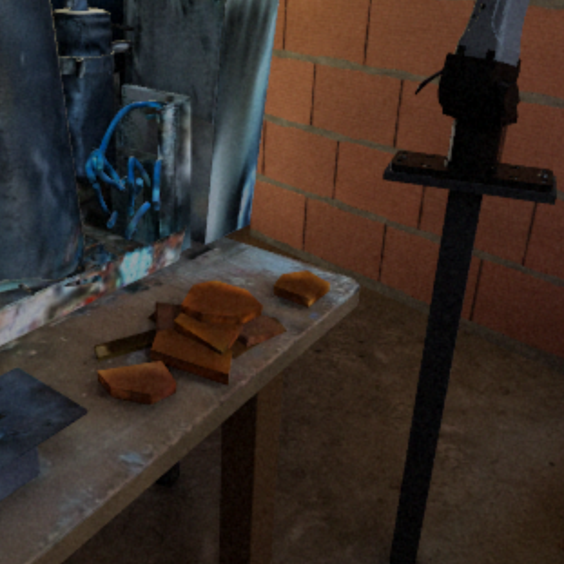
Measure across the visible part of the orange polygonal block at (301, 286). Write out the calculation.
True size ≈ 4.3 cm
Edges: (279, 278), (324, 295)
Apparent size = √((324 - 279)² + (295 - 278)²) = 48 px
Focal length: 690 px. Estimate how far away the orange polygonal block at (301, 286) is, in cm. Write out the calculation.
Distance from the camera = focal length × true size / apparent size = 690 × 4.3 / 48 = 61.8 cm
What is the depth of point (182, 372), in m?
0.511
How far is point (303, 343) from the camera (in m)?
0.568
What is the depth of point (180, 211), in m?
0.661
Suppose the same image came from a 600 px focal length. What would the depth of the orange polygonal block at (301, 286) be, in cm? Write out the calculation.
Distance from the camera = focal length × true size / apparent size = 600 × 4.3 / 48 = 53.8 cm
